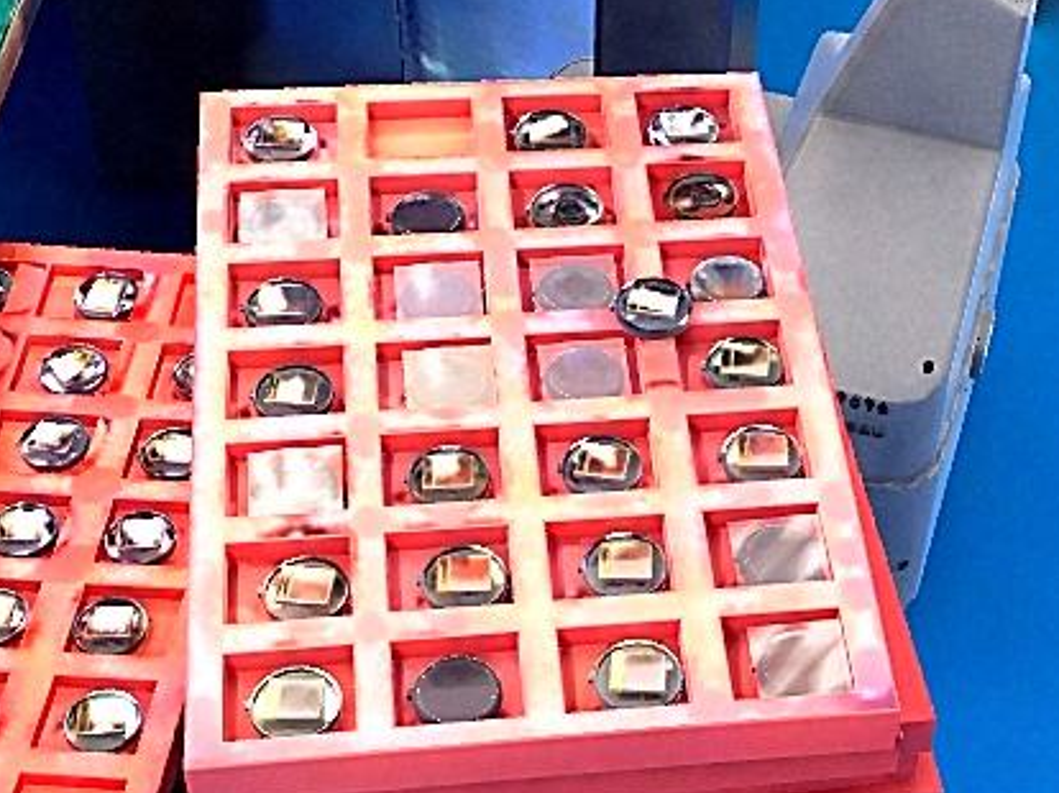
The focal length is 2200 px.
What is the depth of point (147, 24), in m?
2.350
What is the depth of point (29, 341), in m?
1.493
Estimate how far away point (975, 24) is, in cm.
182.0
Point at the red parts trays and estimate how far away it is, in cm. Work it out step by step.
Location: (689, 425)
Endpoints: (192, 451), (833, 396)
Apparent size = sqrt((833 - 192)**2 + (451 - 396)**2) = 643 px
Actual size ~ 34.8 cm
Depth = focal length * actual size / apparent size = 2200 * 34.8 / 643 = 119.1 cm
